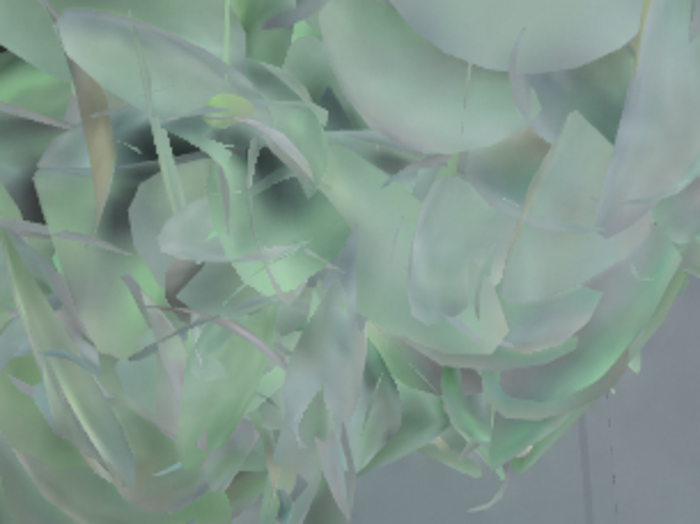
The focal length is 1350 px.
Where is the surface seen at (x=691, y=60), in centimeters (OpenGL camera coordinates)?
(2.9, 1.7, -11.6)

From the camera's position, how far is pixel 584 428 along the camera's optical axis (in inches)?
13.87

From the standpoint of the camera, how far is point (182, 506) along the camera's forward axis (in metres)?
0.110

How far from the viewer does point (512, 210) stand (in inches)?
4.52

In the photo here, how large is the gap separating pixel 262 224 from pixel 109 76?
19 millimetres

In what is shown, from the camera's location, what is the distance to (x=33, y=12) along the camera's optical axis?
103mm

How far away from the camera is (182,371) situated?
0.346 ft

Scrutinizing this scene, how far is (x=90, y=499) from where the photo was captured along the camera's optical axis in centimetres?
11.1

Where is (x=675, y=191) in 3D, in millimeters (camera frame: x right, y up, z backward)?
(28, 6, -118)

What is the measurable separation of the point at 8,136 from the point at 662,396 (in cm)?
27.3

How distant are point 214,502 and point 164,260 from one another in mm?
22

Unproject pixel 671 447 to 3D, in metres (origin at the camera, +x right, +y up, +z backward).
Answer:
(0.082, -0.047, -0.350)

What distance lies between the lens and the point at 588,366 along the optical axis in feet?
0.408

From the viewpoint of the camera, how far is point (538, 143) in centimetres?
11.9

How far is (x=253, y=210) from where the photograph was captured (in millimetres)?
110

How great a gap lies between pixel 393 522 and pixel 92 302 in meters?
0.253

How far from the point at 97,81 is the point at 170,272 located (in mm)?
15
